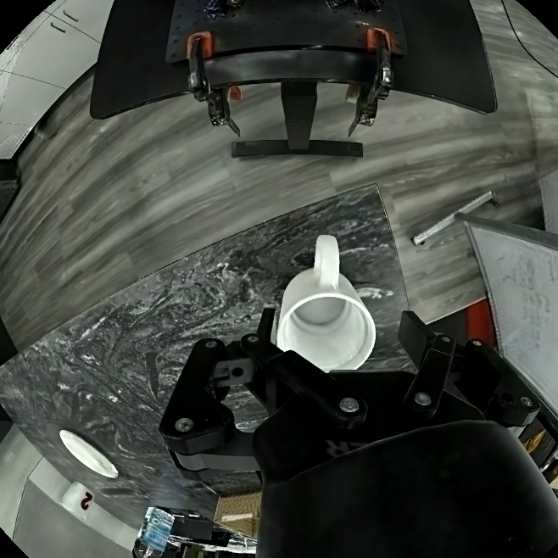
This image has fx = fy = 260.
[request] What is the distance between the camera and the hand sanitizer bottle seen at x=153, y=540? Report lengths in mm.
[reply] That's 473 millimeters.
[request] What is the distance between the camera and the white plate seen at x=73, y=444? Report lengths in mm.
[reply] That's 521 millimeters.
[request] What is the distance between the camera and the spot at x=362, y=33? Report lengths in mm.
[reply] That's 197 millimeters.
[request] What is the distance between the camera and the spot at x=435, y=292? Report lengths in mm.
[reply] That's 1304 millimeters.
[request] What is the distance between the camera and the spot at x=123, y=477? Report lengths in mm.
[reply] That's 549 millimeters.
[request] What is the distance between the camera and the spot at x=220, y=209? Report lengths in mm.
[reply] That's 1250 millimeters.
